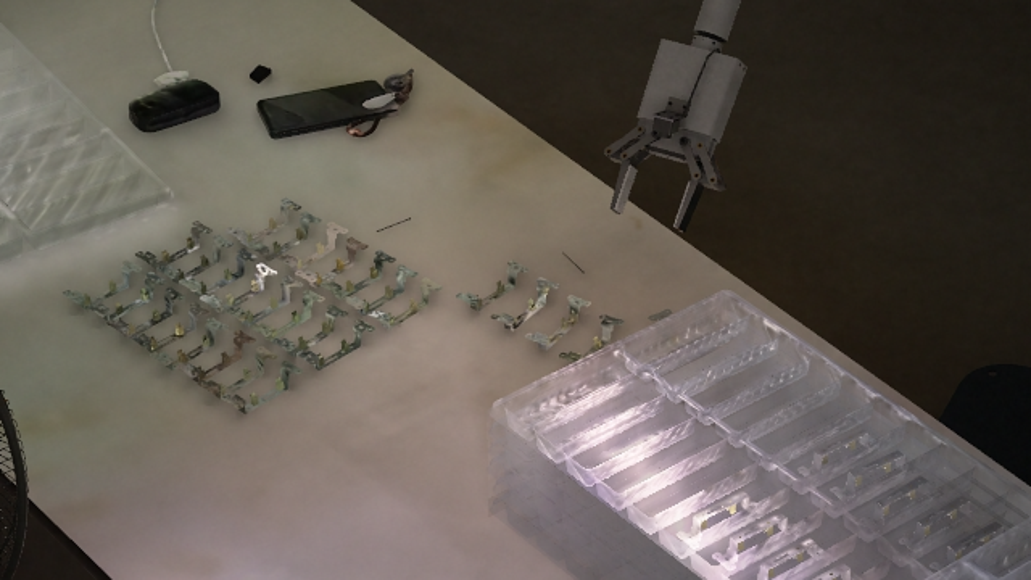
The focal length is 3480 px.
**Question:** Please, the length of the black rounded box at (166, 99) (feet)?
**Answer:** 0.4

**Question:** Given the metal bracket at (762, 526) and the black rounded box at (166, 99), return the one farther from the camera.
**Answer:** black rounded box

